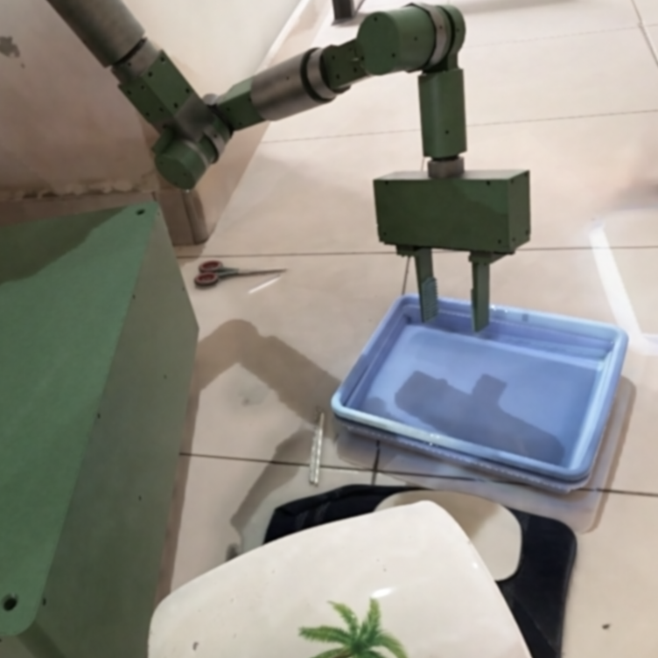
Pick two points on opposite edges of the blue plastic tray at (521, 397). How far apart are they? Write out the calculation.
Real span ≈ 26.3 cm
Opposite edges: (368, 341), (610, 408)
Span in the image = sqrt((610 - 368)^2 + (408 - 341)^2) = 251 px
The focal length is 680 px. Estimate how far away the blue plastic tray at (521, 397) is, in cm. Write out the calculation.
Distance = focal length * real span / span in the image = 680 * 26.3 / 251 = 71.3 cm
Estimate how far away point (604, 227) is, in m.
0.962
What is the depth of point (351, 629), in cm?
37.0
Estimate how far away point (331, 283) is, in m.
1.001
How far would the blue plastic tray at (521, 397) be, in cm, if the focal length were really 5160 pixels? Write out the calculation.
Distance = focal length * real span / span in the image = 5160 * 26.3 / 251 = 540.7 cm
